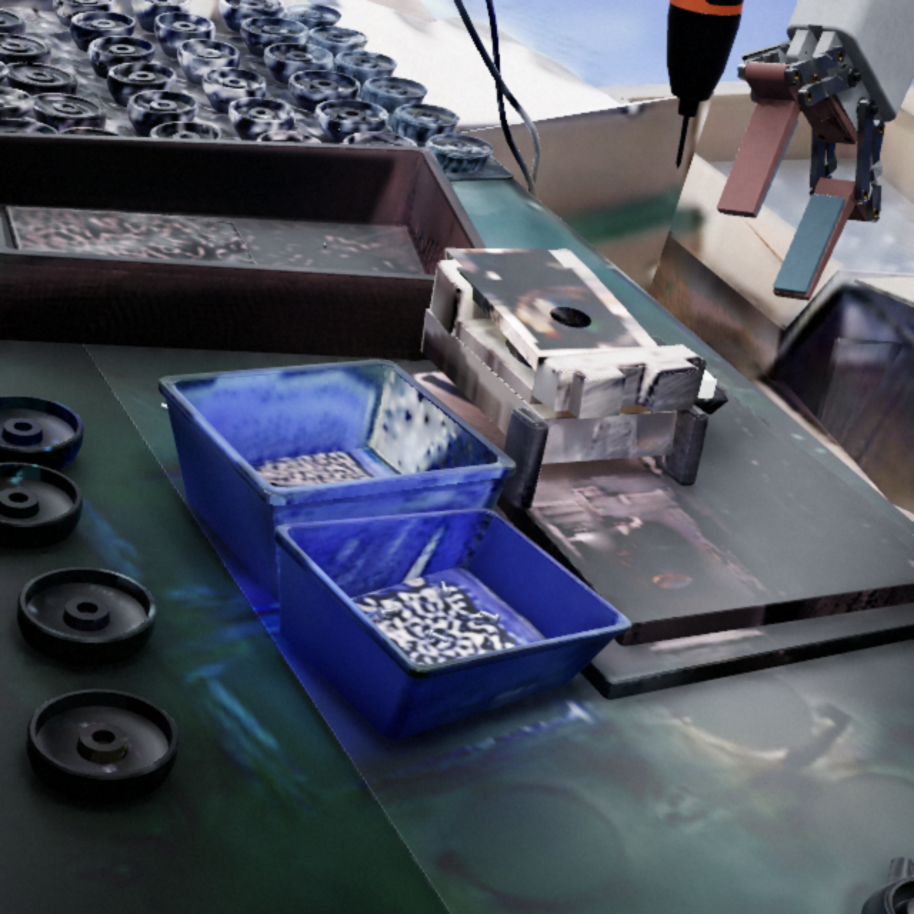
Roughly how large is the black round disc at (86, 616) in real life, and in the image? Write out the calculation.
True size ≈ 6.3 cm
Opposite edges: (17, 616), (155, 616)
Apparent size = 155 - 17 = 138 px
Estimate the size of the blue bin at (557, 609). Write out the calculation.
True size ≈ 15.9 cm
Opposite edges: (283, 636), (615, 608)
Apparent size = √((615 - 283)² + (636 - 608)²) = 333 px
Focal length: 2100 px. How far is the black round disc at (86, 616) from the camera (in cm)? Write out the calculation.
Depth = focal length × true size / apparent size = 2100 × 6.3 / 138 = 95.9 cm
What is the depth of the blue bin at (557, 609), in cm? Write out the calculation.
Depth = focal length × true size / apparent size = 2100 × 15.9 / 333 = 100.3 cm
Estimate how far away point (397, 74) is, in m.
1.93
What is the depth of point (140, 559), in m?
1.05
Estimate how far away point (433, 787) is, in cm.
92.8
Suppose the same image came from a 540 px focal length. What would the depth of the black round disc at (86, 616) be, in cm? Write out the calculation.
Depth = focal length × true size / apparent size = 540 × 6.3 / 138 = 24.7 cm
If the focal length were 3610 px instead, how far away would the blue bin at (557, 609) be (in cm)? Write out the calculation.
Depth = focal length × true size / apparent size = 3610 × 15.9 / 333 = 172.4 cm
